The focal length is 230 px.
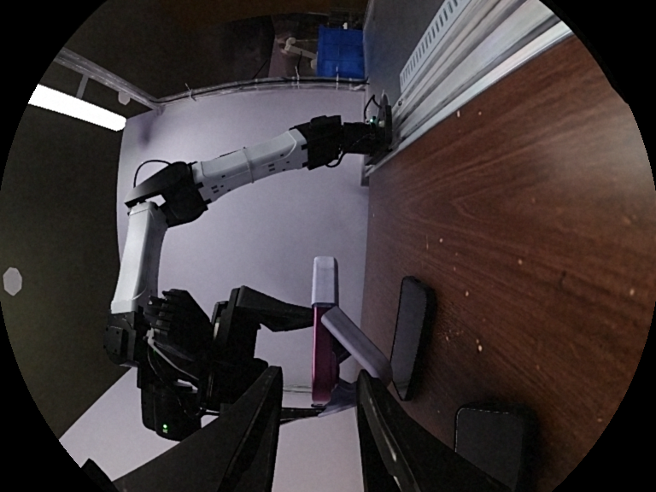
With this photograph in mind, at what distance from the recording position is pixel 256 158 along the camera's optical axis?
1.106 ft

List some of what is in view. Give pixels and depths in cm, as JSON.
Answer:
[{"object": "pink-framed phone", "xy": [320, 367], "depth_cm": 7.9}, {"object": "lavender phone case", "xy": [349, 338], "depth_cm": 8.4}, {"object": "black phone", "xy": [405, 350], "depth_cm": 24.4}, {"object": "black slab", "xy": [523, 413], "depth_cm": 6.3}]

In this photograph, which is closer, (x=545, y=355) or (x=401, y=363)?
(x=545, y=355)

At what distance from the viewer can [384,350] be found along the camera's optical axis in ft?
1.200

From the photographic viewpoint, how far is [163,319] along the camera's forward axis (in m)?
0.097

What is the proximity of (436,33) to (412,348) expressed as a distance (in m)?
0.349

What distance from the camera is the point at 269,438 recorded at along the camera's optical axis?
6.3cm

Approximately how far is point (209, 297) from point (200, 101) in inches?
26.25

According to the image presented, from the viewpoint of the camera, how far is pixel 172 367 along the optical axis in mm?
171

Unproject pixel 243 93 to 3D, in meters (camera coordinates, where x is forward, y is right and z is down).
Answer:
(0.581, -0.270, -0.484)

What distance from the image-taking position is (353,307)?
69.1cm

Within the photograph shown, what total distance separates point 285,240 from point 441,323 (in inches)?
20.72

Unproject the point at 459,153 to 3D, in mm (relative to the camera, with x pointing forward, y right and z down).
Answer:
(163, 113, -80)

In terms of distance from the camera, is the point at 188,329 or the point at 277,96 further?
the point at 277,96

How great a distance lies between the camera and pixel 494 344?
11.2 cm

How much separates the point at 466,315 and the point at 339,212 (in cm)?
52.3

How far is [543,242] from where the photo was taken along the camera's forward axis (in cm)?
8.1

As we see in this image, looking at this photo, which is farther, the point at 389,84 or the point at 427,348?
the point at 389,84
